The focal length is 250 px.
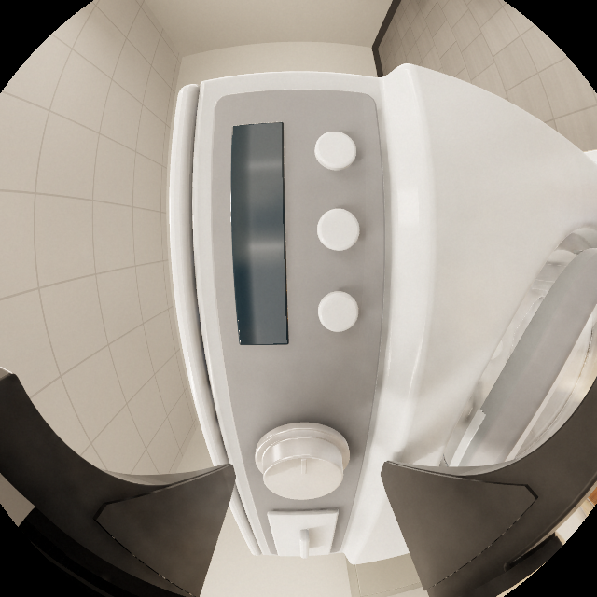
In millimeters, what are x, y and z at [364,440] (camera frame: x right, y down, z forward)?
(35, 75, 114)

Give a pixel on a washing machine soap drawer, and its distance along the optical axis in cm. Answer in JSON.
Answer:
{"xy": [314, 531], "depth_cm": 13.1}

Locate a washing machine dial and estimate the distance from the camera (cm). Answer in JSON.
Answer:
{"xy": [286, 462], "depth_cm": 9.3}

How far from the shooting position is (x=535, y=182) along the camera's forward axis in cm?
7.1

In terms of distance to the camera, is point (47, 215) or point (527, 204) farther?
point (47, 215)

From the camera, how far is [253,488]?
0.400ft

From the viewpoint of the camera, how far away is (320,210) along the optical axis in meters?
0.090

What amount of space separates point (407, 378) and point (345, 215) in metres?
0.070

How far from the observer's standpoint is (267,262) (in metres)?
0.093

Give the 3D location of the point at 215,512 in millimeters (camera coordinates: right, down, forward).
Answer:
(-33, 85, 69)

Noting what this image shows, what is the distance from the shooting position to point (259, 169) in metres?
0.085

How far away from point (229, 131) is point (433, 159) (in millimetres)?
79

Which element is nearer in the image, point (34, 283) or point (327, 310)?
point (327, 310)

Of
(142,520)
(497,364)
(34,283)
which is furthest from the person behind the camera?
(34,283)

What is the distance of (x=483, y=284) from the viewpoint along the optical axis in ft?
0.268

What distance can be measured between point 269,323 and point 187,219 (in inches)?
2.12

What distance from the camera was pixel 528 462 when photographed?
1.06 inches

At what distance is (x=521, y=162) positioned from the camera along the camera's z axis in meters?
0.070

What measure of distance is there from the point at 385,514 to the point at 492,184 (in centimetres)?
19.5
